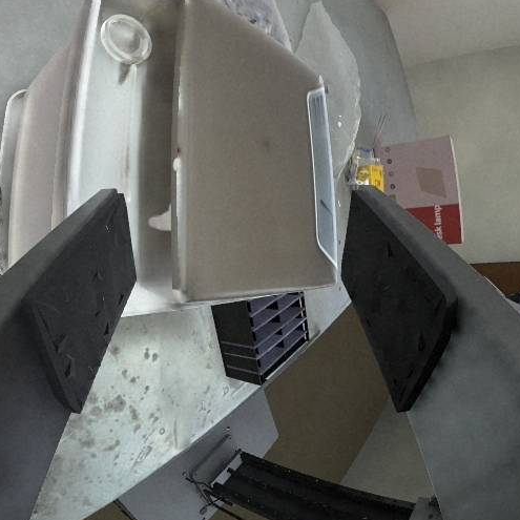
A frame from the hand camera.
In the left-right direction, the flat purple-gray slat is displaced from the claw by 3.5 cm to the right.
I need to move sideways to line up with pixel (x=130, y=33), and the move is 5.4 cm to the left.
Centering the claw on pixel (x=250, y=47) means moving it 0.7 cm to the right and 5.3 cm up.
To center on pixel (x=264, y=359), the arm must translate right.
The forward distance from the fingertips along the approach axis to the flat purple-gray slat is 21.4 cm.
In the wrist camera frame, the gripper points at the flat purple-gray slat by going down.
In the gripper frame, the vertical correction needed to align with pixel (x=264, y=359) is 24.8 cm down.
